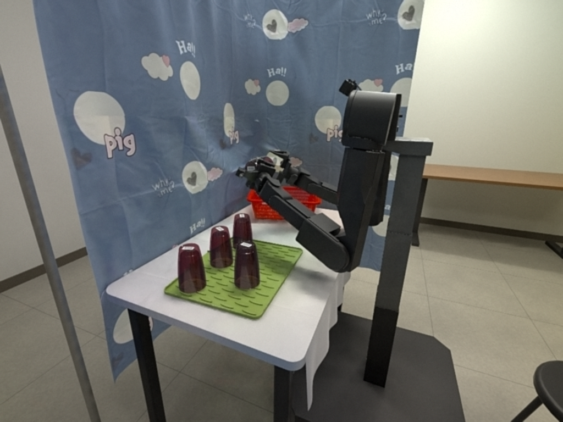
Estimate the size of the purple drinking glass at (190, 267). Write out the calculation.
Real size ≈ 13.7 cm
Endpoints: (189, 243), (193, 292)
Size in pixels = √((193 - 189)² + (292 - 243)²) = 49 px
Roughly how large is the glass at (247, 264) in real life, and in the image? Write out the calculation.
Real size ≈ 13.8 cm
Endpoints: (247, 240), (247, 289)
Size in pixels = 289 - 240 = 49 px
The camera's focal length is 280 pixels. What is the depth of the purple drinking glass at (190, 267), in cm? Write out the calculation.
Depth = focal length × real size / size in pixels = 280 × 13.7 / 49 = 78.3 cm
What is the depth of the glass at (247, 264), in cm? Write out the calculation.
Depth = focal length × real size / size in pixels = 280 × 13.8 / 49 = 78.9 cm
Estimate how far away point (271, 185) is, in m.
0.903
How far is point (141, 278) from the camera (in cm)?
83.7
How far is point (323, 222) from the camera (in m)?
0.797
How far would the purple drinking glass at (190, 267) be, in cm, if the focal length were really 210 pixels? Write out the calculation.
Depth = focal length × real size / size in pixels = 210 × 13.7 / 49 = 58.7 cm
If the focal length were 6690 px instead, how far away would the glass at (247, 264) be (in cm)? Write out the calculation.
Depth = focal length × real size / size in pixels = 6690 × 13.8 / 49 = 1884.1 cm
